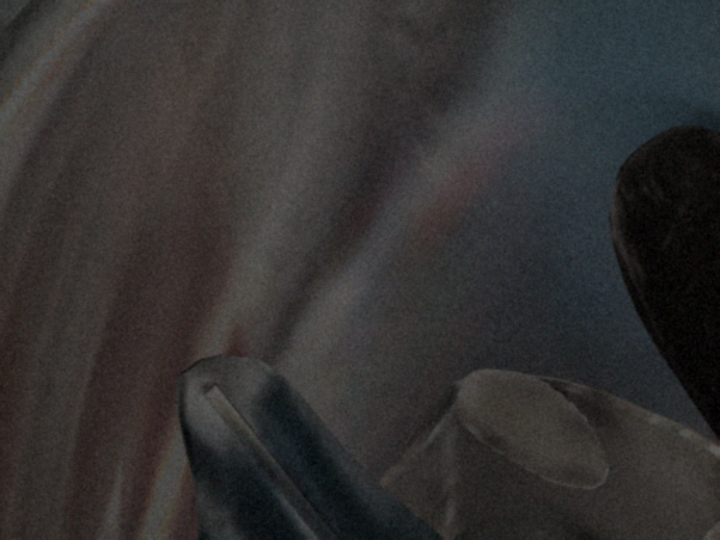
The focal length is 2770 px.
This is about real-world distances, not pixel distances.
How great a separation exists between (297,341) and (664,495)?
0.272 ft

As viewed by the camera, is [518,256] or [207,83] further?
[518,256]

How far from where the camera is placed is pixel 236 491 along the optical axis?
0.439m

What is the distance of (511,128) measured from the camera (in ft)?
1.705

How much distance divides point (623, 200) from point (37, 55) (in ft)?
0.388

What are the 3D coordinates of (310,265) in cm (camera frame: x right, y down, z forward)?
(-0.9, -0.1, 51.0)

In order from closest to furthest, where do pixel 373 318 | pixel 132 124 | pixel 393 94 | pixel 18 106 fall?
1. pixel 18 106
2. pixel 132 124
3. pixel 393 94
4. pixel 373 318

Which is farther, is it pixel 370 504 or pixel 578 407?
pixel 578 407

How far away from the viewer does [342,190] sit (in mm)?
506

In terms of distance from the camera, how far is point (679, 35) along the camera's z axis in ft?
1.681

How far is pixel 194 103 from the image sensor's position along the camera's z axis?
1.525ft

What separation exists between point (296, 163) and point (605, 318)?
3.84 inches

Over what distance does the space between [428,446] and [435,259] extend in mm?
37

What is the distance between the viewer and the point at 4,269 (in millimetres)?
430

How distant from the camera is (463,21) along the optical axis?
496 millimetres

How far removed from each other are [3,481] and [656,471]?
0.513 ft

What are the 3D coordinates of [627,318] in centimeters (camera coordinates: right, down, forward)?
(5.4, 1.0, 56.4)

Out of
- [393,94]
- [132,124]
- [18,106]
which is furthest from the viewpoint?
[393,94]

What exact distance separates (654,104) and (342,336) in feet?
0.242

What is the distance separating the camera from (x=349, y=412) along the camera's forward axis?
1.781 ft

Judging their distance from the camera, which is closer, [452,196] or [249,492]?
[249,492]

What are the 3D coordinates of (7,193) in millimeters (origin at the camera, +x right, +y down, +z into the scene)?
(-54, -12, 427)

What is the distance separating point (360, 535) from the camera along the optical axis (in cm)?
45.0
